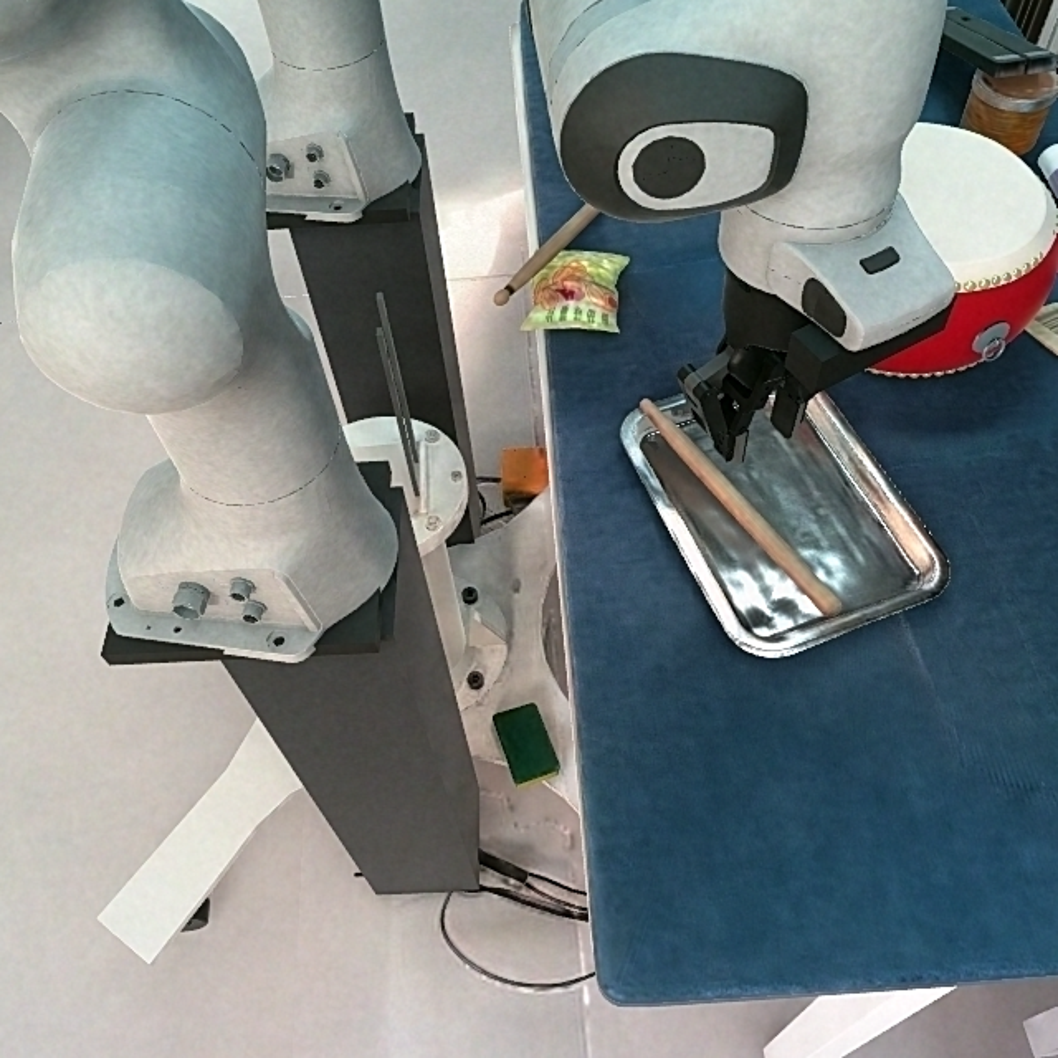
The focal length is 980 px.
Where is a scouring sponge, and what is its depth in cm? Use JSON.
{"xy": [516, 726], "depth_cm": 131.9}
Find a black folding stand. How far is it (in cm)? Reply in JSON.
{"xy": [961, 35], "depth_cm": 104.0}
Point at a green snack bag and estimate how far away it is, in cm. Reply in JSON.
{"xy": [589, 273], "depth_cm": 91.2}
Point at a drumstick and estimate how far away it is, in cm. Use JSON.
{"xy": [827, 609], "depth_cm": 71.1}
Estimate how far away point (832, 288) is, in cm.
48.8
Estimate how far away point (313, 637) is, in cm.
71.5
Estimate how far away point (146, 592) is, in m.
0.712
